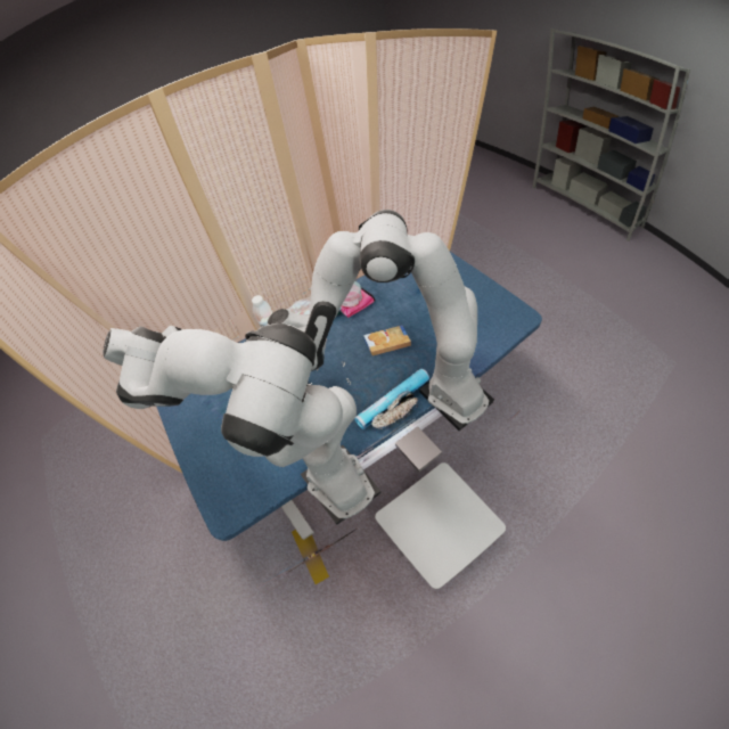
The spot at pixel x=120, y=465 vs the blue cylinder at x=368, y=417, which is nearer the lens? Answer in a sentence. Between the blue cylinder at x=368, y=417 and the spot at pixel x=120, y=465, the nearer to the camera turns out to be the blue cylinder at x=368, y=417.
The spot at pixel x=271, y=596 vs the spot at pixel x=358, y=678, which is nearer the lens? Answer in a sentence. Between the spot at pixel x=358, y=678 and the spot at pixel x=271, y=596, the nearer to the camera turns out to be the spot at pixel x=358, y=678.
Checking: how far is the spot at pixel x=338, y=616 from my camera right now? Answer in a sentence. The spot at pixel x=338, y=616 is at a depth of 151 cm.
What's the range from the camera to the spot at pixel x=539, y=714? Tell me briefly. The depth of the spot at pixel x=539, y=714 is 107 cm.
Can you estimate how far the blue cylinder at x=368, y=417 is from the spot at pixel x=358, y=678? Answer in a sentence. From the spot at pixel x=358, y=678 to the blue cylinder at x=368, y=417 it is 126 cm.
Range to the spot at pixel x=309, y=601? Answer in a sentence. The distance between the lens and the spot at pixel x=309, y=601 is 156 cm.
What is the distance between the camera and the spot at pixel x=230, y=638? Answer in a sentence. In this image, the depth of the spot at pixel x=230, y=638 is roughly 145 cm.
